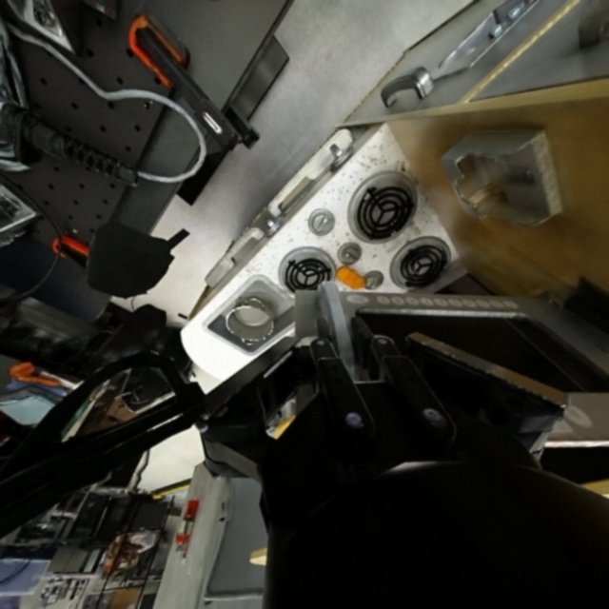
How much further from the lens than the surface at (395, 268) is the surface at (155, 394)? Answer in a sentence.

The depth offset of the surface at (155, 394) relative to the surface at (395, 268) is 64.9 centimeters.

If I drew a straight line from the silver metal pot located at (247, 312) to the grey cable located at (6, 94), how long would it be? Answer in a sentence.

Taking depth into account, the silver metal pot located at (247, 312) and the grey cable located at (6, 94) are 52.5 centimeters apart.

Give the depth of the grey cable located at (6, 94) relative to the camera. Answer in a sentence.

The grey cable located at (6, 94) has a depth from the camera of 20.3 centimeters.

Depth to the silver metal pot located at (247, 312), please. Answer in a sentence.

Looking through the camera, the silver metal pot located at (247, 312) is about 67.1 centimeters away.

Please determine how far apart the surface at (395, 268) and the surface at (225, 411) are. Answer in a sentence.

The straight-line distance between the surface at (395, 268) and the surface at (225, 411) is 50.9 centimeters.

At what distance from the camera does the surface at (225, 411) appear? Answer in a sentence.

By my estimate, the surface at (225, 411) is 8.0 centimeters from the camera.

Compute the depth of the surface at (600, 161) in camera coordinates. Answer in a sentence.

The camera sees the surface at (600, 161) at a depth of 12.6 centimeters.

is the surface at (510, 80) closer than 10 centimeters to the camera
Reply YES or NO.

NO.

